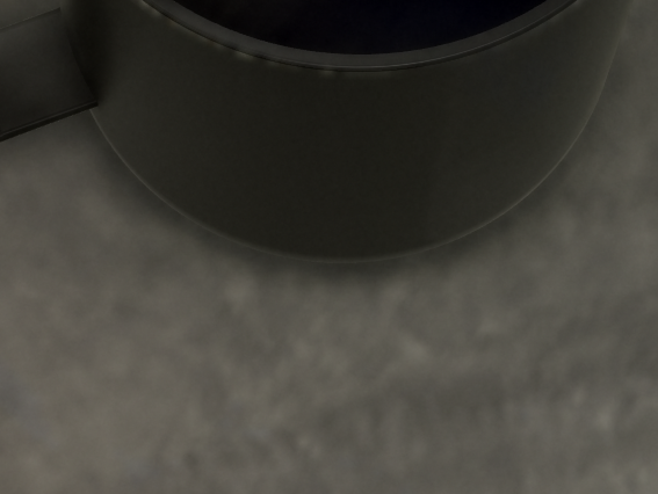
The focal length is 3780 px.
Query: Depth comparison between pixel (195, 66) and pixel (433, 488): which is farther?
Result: pixel (433, 488)
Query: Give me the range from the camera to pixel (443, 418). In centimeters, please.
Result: 53.5
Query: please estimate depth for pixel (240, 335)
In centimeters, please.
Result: 54.3
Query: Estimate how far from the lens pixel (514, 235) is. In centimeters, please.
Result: 54.8
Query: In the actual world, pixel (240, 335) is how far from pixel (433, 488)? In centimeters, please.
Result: 3.6
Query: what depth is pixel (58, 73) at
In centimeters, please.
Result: 52.1
